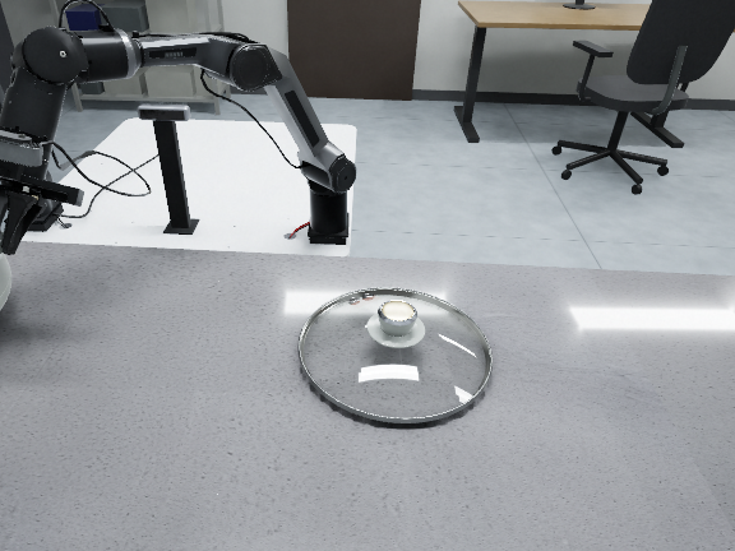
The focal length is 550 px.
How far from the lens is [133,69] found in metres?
0.647

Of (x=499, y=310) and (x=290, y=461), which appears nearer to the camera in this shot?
(x=290, y=461)

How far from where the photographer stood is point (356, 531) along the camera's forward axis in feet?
1.580

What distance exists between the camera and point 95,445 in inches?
21.02

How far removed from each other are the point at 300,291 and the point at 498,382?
0.291m

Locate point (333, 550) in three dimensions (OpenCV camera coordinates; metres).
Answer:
(-0.029, 0.235, 0.466)

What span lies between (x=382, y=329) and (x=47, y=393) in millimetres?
384

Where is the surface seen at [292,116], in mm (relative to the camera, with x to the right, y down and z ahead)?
(-120, -253, 863)

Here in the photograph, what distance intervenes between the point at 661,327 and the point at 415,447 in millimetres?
397

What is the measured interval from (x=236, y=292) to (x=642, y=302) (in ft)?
1.851

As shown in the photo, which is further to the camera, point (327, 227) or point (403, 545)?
point (327, 227)

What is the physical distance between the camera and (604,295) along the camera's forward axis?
794 mm

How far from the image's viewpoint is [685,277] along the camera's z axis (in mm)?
843

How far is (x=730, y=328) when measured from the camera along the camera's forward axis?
74.8cm

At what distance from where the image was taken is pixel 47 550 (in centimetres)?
44.6

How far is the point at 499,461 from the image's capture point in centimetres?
55.3

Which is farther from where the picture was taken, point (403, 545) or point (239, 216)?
point (239, 216)
